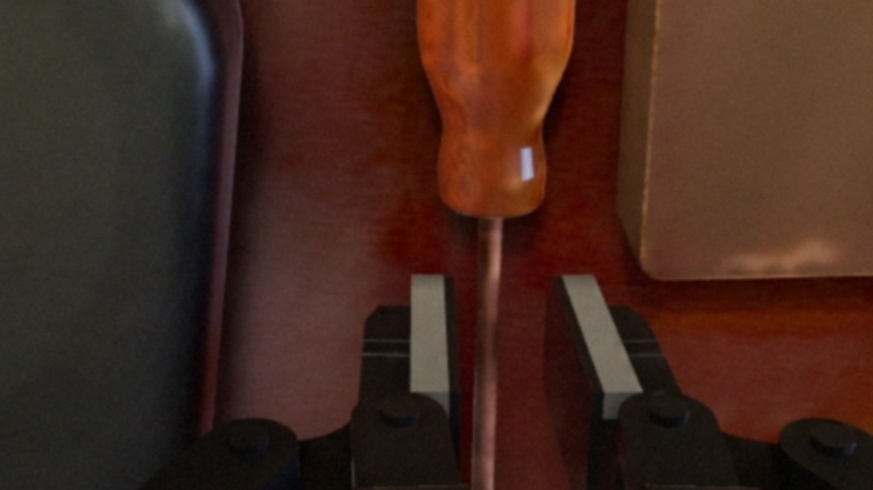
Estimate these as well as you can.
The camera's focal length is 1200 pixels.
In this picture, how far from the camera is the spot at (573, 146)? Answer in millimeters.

199 mm

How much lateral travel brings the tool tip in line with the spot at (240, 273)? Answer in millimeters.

43 mm left

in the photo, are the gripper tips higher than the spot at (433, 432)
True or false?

true

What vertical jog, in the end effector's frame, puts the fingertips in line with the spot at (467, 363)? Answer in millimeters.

15 mm down

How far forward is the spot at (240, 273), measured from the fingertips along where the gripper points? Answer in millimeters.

21 mm

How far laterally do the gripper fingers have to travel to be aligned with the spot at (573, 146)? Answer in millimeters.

13 mm right

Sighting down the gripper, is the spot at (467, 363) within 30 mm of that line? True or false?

true

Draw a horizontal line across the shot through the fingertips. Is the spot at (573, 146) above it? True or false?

true

